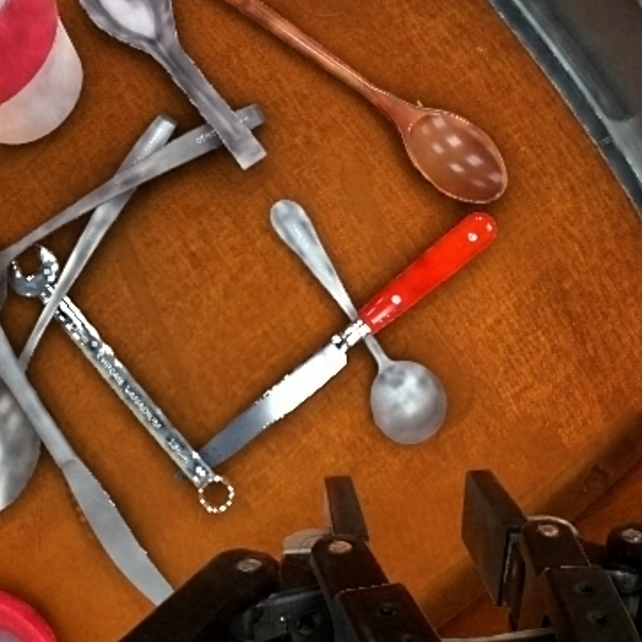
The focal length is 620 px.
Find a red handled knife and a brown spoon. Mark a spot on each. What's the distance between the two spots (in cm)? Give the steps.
Red handled knife: at (289, 397), depth ≈ 31.1 cm
Brown spoon: at (455, 156), depth ≈ 30.2 cm
Difference in the image plane ≈ 15.4 cm
Depth difference = 31.1 − 30.2 = 0.9 cm
Total distance = √(difference in the image plane² + depth difference²) = √(15.4² + 0.9²) = 15.4 cm
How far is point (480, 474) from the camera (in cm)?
15.8
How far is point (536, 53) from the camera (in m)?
0.300
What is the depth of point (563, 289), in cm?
31.7
